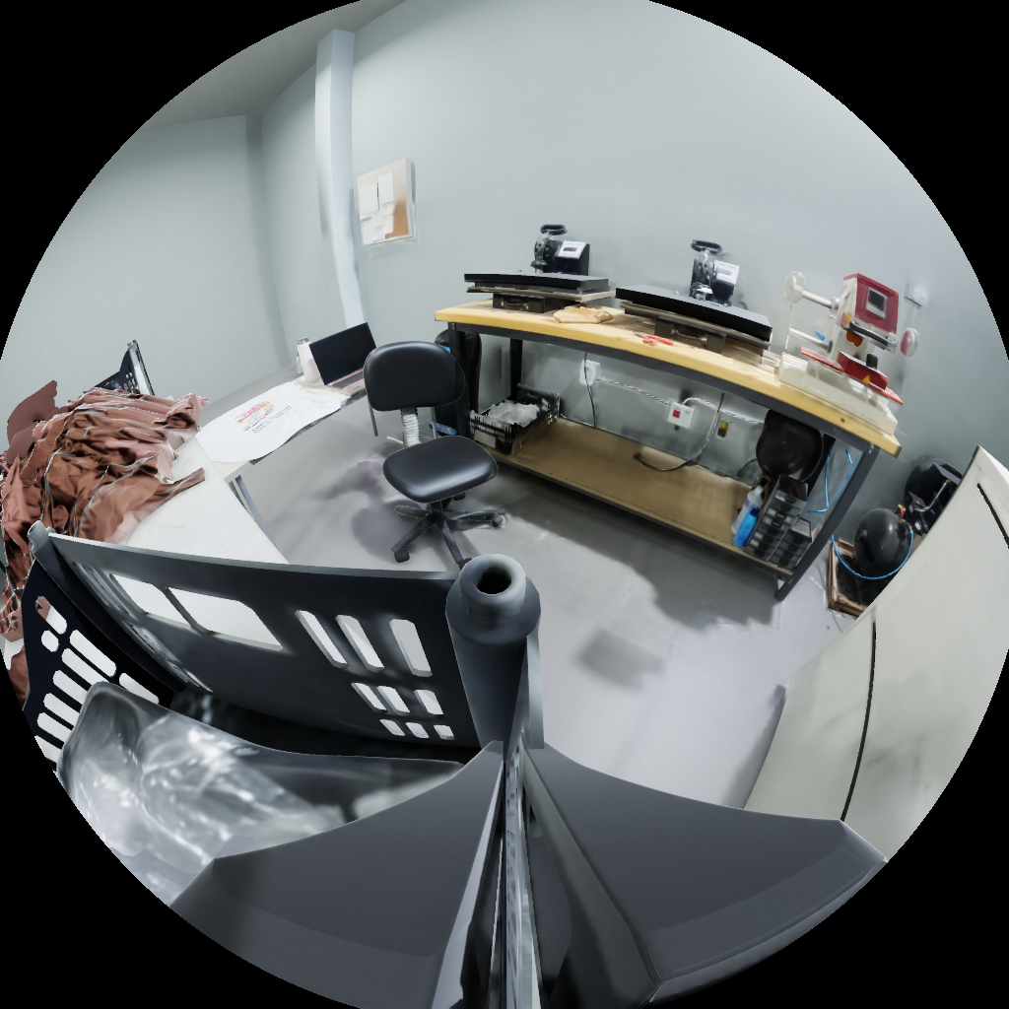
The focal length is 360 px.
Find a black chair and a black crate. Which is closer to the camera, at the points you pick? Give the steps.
Black chair: pixel (443, 462), depth ≈ 135.8 cm
Black crate: pixel (144, 383), depth ≈ 57.3 cm
Comparison: 57.3 < 135.8
Answer: black crate
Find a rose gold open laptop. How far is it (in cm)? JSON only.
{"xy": [343, 363], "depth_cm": 149.4}
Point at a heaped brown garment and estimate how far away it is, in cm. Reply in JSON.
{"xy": [112, 474], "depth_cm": 32.3}
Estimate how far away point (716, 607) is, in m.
1.259
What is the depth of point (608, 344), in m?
1.137
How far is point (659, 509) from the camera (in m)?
1.472
